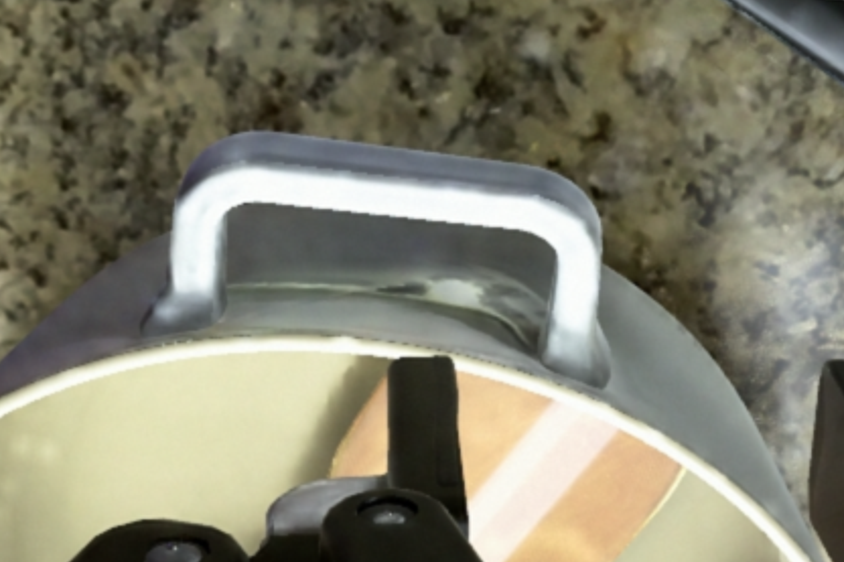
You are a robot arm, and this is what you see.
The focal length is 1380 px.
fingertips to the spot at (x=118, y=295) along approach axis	12.9 centimeters
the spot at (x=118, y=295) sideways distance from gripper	left 9.0 centimeters
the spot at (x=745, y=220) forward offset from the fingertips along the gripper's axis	18.7 centimeters
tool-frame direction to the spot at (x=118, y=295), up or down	down
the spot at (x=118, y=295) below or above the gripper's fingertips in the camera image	above
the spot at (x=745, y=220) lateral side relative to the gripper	right
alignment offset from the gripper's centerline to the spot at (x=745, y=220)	right 6.1 centimeters; down 3.1 centimeters
